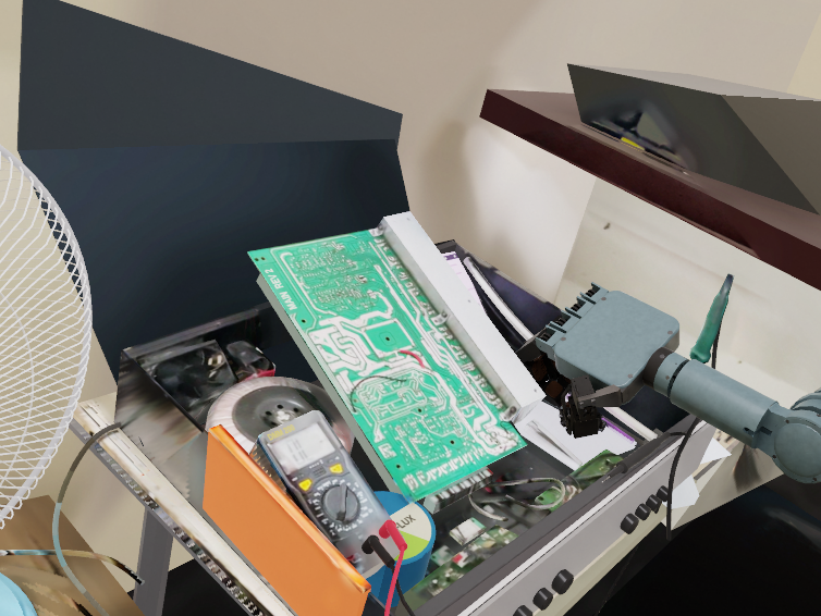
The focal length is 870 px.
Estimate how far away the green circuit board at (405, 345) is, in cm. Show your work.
Actual size: about 30.2 cm
Edge pixels: (335, 235), (491, 479)
Size in the image = sqrt((491 - 335)^2 + (479 - 235)^2) = 290 px
Depth = focal length * actual size / size in the image = 870 * 30.2 / 290 = 90.6 cm
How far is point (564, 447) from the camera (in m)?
0.919
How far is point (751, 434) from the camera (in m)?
0.776
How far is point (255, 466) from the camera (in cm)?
67.9
